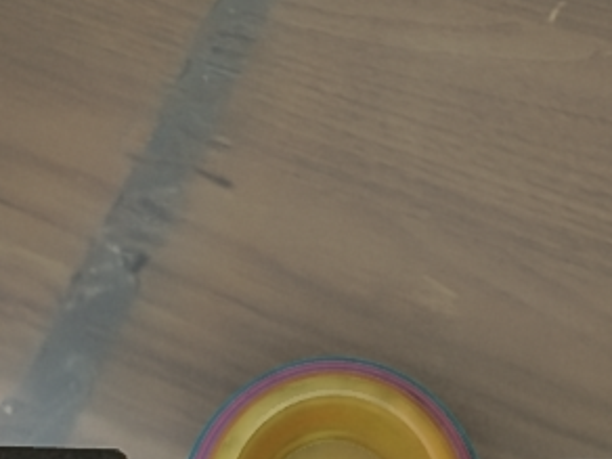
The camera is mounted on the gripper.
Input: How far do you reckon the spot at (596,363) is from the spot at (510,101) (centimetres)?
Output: 9 cm
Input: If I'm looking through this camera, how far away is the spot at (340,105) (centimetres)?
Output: 32 cm
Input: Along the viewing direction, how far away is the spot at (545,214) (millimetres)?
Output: 311 mm
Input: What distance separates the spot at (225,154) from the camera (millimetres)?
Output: 318 mm
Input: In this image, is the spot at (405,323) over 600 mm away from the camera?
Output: No
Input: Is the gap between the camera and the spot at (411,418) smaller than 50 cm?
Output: Yes
